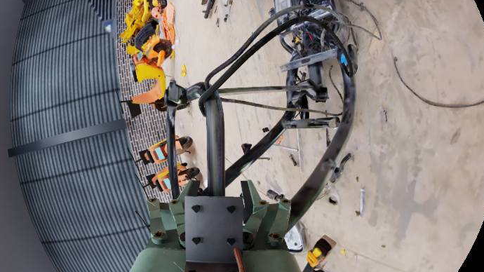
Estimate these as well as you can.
From the jaws, how far left or right is the surface at (351,73)? Report lengths in mm. Reply in plain English.
=> Lining my fingers up with the surface at (351,73) takes a sideways move of 195 mm right.
How should I move — left/right, up/down — so the gripper aims at the surface at (372,105)? Report lengths in mm. Reply in plain English.
=> The in-plane displacement between the gripper axis and the surface at (372,105) amounts to 389 mm right and 88 mm up.
Left/right offset of the surface at (287,69) with respect to the end effector? Report lengths in mm. Reply in plain English.
=> Laterally, the surface at (287,69) lies away from the gripper tips by 177 mm right.
What distance along the pointing axis separates the jaws from the surface at (372,105)? Report lengths in mm. Reply in plain English.
=> The surface at (372,105) lies ahead of the gripper tips, along the gripper axis, by 208 mm.
By how much should the gripper move forward to bring its tips level with the surface at (287,69)? Report lengths in mm. Reply in plain English.
=> The approach-axis offset between the TCP and the surface at (287,69) is 316 mm.
